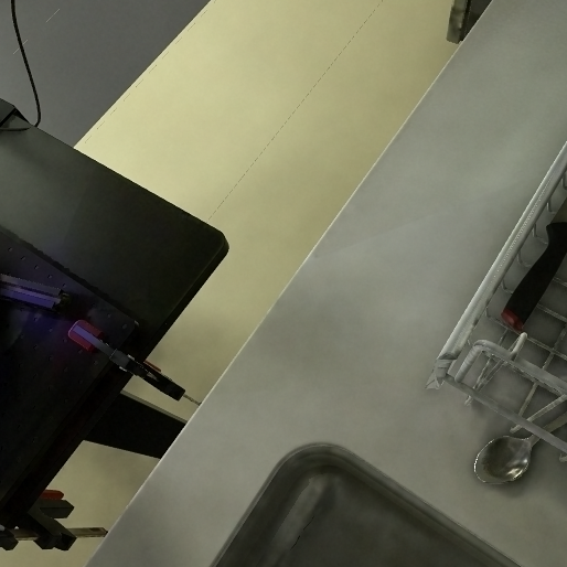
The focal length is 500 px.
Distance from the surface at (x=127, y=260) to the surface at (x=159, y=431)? About 44.0 centimeters
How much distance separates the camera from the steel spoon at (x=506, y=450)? About 43.3 centimeters
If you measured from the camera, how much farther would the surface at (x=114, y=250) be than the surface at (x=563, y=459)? About 23.2 centimeters
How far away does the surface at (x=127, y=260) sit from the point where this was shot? About 63.3 centimeters
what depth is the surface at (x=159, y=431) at About 94.3 centimeters
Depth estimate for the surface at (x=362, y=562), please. About 53.2 centimeters
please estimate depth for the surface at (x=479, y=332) About 48.5 centimeters
